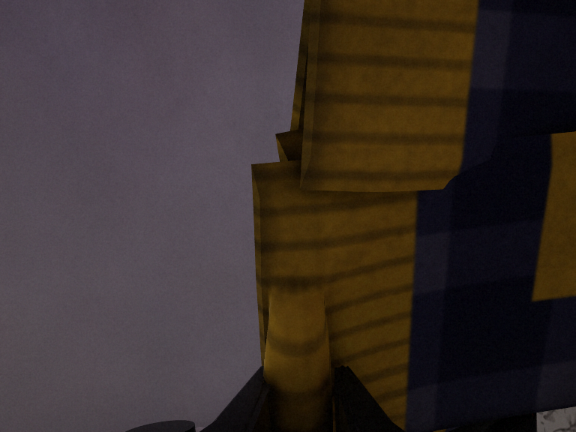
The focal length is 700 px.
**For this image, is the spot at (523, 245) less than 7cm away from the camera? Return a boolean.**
False

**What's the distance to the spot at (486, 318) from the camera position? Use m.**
About 0.155m.

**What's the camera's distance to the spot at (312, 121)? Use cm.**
About 12.6cm.

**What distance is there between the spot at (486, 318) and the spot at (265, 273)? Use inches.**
About 2.1in.

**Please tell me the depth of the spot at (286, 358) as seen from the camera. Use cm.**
About 12.6cm.

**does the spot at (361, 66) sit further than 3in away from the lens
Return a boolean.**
True

